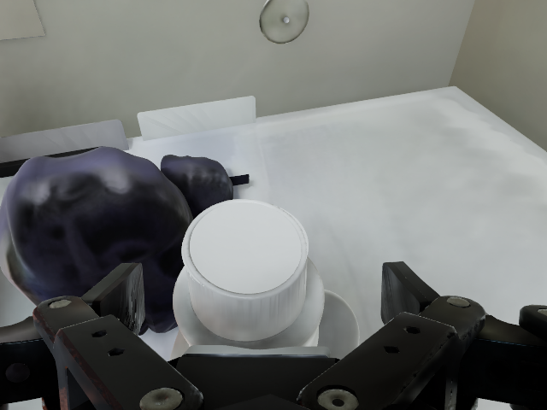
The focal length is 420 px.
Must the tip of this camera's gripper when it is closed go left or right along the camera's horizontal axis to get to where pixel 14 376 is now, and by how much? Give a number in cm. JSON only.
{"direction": "left", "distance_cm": 5.9}

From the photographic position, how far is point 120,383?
0.211 ft

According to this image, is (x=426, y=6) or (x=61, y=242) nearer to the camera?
(x=61, y=242)

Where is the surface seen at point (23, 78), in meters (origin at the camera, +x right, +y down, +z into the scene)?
(-0.469, -0.238, 0.780)

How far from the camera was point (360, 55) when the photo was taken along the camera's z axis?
3.156 feet

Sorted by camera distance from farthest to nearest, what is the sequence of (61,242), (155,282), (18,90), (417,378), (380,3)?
(380,3), (18,90), (155,282), (61,242), (417,378)

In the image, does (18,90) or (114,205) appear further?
(18,90)

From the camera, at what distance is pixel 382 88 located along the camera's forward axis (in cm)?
104.3

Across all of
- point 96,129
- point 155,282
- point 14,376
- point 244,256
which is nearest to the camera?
point 14,376

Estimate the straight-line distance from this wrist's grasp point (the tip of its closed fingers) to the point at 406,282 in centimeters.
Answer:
5.7

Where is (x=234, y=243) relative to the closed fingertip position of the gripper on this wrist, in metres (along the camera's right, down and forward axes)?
(-0.010, -0.015, -0.017)

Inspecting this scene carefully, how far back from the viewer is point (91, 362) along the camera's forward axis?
70 millimetres

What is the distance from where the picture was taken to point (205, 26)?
2.679 feet

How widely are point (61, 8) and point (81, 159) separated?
18.23 inches

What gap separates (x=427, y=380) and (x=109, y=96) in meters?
0.895

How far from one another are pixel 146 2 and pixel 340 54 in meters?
0.428

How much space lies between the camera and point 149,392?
0.202ft

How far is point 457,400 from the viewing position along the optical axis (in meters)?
0.102

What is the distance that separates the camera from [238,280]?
132 millimetres

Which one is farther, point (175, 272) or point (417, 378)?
point (175, 272)

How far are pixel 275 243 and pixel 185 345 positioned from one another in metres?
0.097

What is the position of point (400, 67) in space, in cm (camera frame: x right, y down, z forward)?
(31.1, -33.6, 101.9)

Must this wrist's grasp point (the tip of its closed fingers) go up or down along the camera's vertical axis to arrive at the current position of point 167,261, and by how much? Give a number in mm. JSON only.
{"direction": "down", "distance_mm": 27}

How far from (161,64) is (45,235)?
0.576 m

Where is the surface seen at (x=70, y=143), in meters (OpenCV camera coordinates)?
(-0.321, -0.098, 0.657)

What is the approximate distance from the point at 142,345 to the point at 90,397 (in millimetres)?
12

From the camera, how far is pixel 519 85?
2.937 feet
